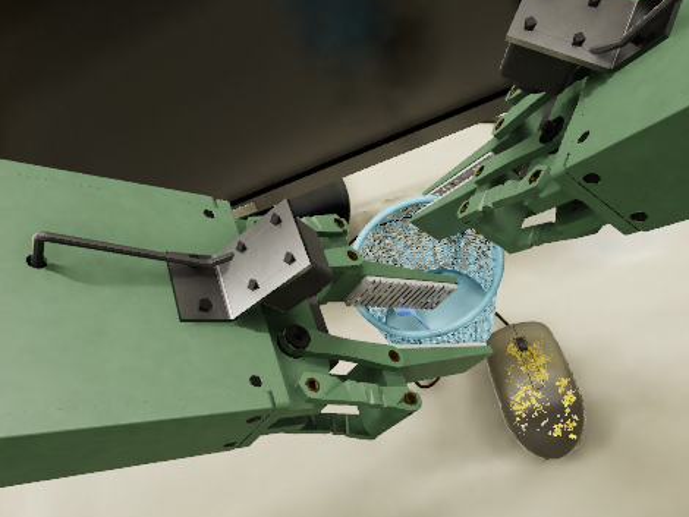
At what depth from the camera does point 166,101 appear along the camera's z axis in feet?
1.152

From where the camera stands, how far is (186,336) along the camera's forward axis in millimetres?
143

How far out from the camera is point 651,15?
15.1 cm

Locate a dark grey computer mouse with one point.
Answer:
[535, 440]

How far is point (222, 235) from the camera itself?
0.596 ft

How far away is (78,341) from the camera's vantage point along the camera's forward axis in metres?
0.124

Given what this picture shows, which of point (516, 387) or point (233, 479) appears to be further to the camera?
point (233, 479)

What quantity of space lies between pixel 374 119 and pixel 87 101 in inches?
8.11

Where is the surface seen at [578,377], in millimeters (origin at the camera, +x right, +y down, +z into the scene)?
(196, 107, 378)

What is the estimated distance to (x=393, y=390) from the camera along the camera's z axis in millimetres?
180

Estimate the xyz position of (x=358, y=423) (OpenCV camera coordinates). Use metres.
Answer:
(0.006, 0.077, 0.194)

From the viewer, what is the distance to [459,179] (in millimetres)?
273

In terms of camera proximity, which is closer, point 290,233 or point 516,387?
point 290,233

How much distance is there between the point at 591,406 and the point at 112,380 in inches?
14.62

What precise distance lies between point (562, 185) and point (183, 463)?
0.429m

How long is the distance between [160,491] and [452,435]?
297mm

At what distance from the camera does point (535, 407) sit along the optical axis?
0.343 m

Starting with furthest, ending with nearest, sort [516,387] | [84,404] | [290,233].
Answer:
[516,387] > [290,233] > [84,404]
